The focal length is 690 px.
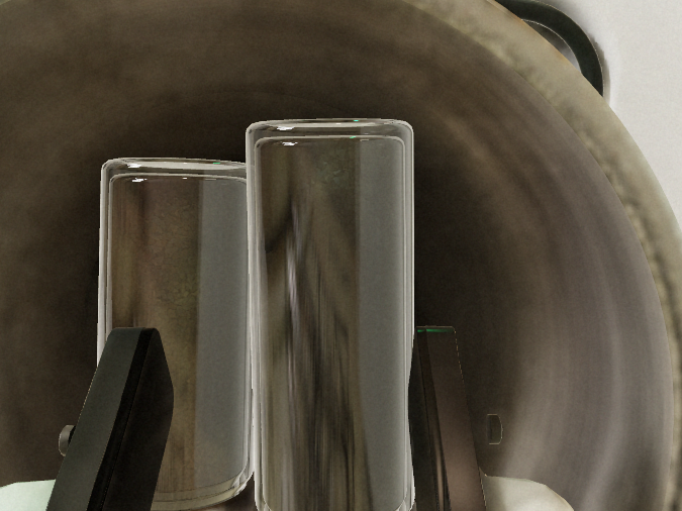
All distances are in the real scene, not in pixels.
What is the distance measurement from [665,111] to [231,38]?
0.16m

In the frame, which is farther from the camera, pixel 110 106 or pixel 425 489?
pixel 110 106

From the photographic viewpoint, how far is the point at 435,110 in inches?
6.32

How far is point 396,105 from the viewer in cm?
16.9

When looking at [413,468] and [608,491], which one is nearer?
[413,468]

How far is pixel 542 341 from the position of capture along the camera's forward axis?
6.86 inches

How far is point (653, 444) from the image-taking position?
0.439 feet

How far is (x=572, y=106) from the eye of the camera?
0.388 ft

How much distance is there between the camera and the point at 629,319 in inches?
5.42

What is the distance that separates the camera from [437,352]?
0.11 m

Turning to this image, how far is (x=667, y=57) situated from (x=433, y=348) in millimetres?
183

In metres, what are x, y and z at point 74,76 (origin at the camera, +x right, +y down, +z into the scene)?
(-0.060, -0.040, 0.152)

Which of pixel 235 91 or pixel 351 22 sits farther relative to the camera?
pixel 235 91

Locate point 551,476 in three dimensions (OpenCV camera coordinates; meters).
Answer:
(0.050, 0.052, 0.166)

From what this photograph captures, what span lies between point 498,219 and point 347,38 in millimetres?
61

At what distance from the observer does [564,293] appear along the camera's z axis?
0.530 feet

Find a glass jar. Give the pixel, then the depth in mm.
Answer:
(327, 490), 159 mm

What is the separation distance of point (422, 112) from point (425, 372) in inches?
3.13
